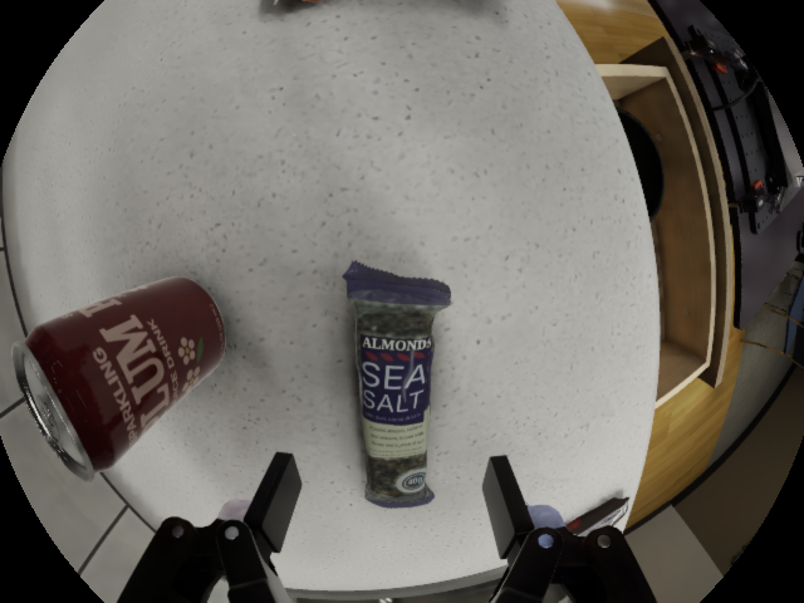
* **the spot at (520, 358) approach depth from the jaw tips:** 4 cm
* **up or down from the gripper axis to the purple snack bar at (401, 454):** down
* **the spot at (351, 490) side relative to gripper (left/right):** left
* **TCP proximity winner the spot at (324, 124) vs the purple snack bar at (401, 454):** the purple snack bar at (401, 454)
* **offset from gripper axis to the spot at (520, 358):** 7 cm right and 3 cm up
